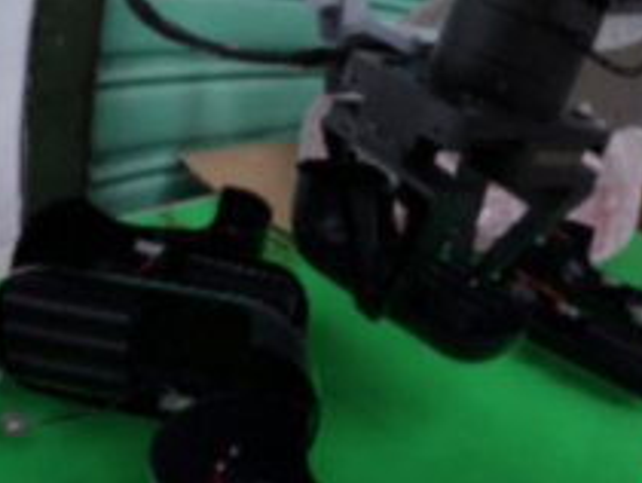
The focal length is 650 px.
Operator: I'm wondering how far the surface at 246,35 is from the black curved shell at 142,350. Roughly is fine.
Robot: ~35 centimetres.
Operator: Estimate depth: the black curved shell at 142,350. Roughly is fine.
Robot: ~26 centimetres.
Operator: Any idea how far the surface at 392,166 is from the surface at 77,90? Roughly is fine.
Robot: ~29 centimetres.
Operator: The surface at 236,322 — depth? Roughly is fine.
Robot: ~26 centimetres.
